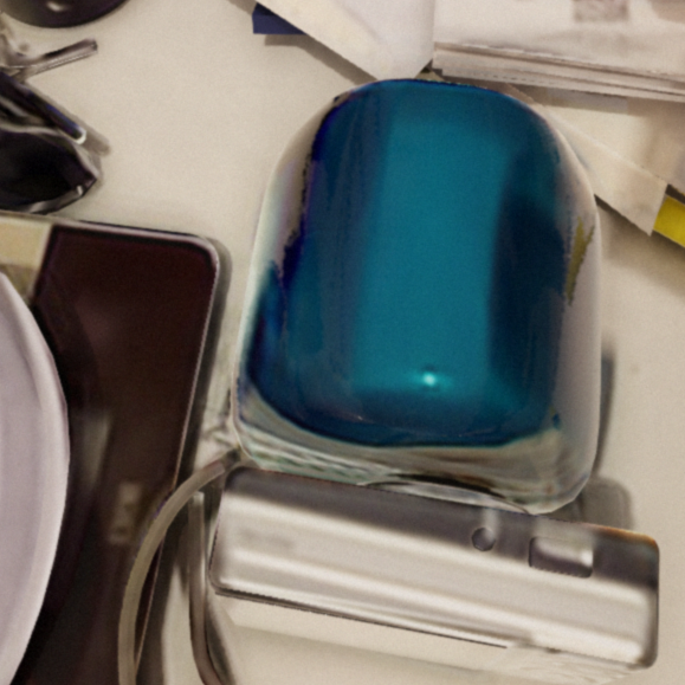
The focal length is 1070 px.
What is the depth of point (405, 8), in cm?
29.2
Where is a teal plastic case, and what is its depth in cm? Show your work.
Pixel: (441, 218)
Opposite edges: (252, 257), (600, 316)
Size in pixels = sqrt((600 - 252)**2 + (316 - 257)**2) = 353 px
Physical size ~ 8.7 cm
Distance = focal length * physical size / size in pixels = 1070 * 8.7 / 353 = 26.4 cm
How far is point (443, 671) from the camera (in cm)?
25.4
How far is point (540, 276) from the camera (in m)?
0.24
